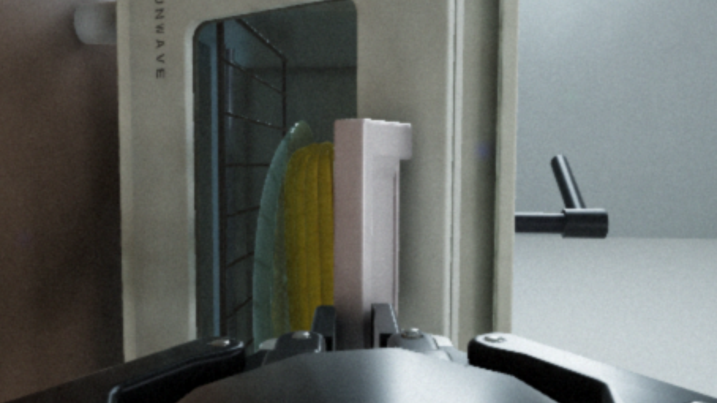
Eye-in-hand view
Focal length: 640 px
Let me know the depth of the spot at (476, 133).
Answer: 28.3 centimetres
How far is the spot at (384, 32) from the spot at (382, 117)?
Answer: 2.8 centimetres
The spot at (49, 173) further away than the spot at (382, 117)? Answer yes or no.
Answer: Yes
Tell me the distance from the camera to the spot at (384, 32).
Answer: 21.1 centimetres
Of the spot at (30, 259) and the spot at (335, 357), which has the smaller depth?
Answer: The spot at (335, 357)
